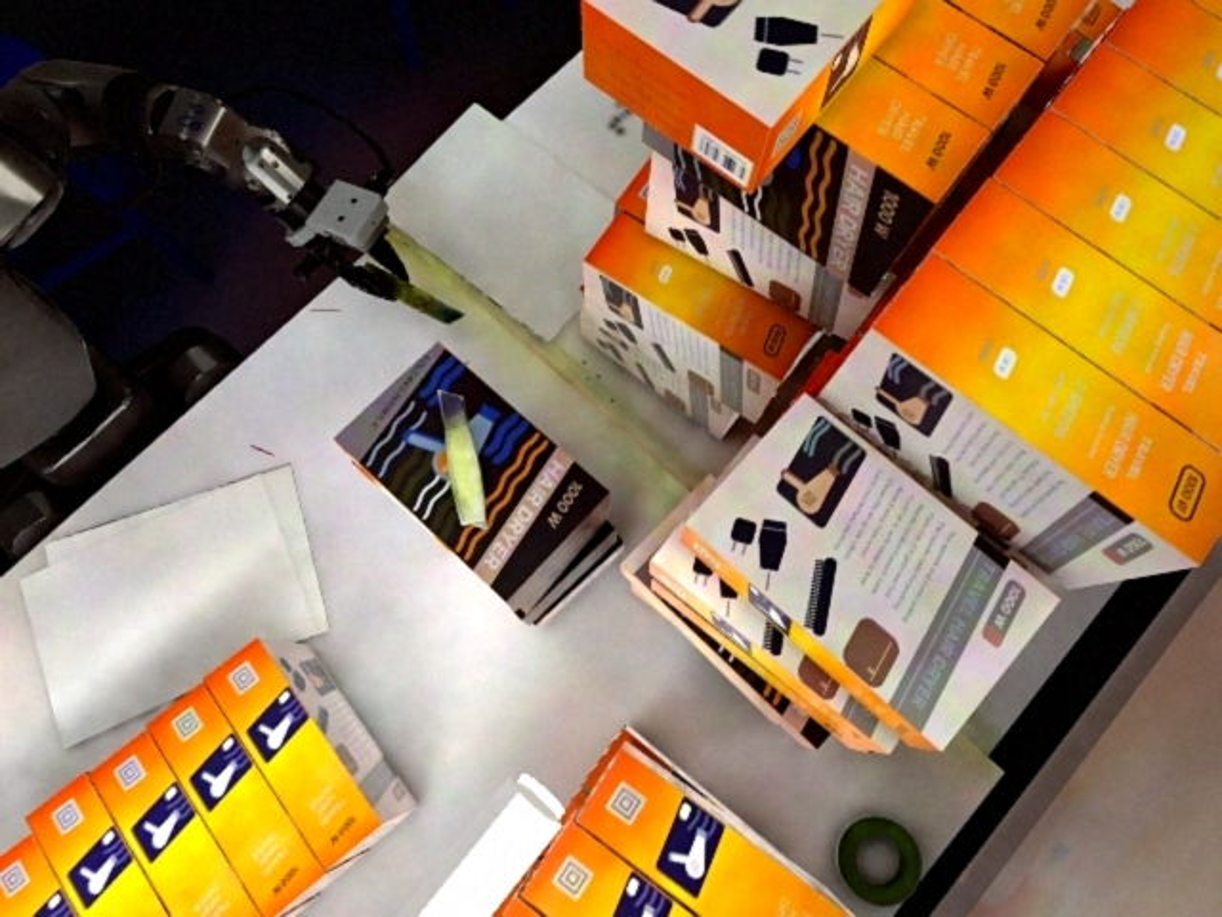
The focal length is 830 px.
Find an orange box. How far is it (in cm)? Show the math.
Position in the image: (191, 730)
Edges: (169, 706), (322, 889)
Size in the image = sqrt((322 - 169)**2 + (889 - 706)**2) = 239 px
Actual size ~ 19.2 cm
Distance = focal length * actual size / size in the image = 830 * 19.2 / 239 = 66.7 cm
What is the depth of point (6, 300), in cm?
60.9
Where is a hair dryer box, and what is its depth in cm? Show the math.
Position in the image: (837, 524)
Edges: (733, 468), (996, 681)
Size in the image = sqrt((996 - 733)**2 + (681 - 468)**2) = 338 px
Actual size ~ 18.5 cm
Distance = focal length * actual size / size in the image = 830 * 18.5 / 338 = 45.4 cm
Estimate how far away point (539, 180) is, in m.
0.932
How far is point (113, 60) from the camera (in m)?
1.914
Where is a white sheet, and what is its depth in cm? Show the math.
Position in the image: (178, 568)
Edges: (42, 664), (289, 554)
Size in the image = sqrt((289 - 42)**2 + (664 - 554)**2) = 270 px
Actual size ~ 25.3 cm
Distance = focal length * actual size / size in the image = 830 * 25.3 / 270 = 77.8 cm
